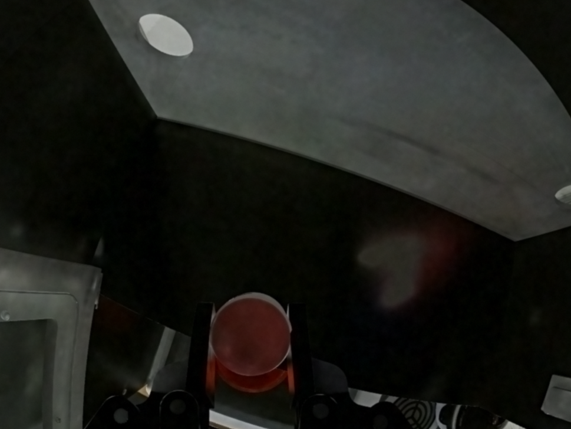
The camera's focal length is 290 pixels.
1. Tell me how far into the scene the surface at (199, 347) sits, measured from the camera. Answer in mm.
~88 millimetres.
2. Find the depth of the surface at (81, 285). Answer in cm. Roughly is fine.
~13 centimetres.
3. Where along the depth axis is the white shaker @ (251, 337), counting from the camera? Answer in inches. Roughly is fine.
~3 inches.
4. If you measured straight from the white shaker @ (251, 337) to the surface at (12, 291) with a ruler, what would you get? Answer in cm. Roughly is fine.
~10 centimetres.
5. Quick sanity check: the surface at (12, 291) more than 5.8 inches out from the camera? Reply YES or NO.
NO.
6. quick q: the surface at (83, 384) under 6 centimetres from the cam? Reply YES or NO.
NO.
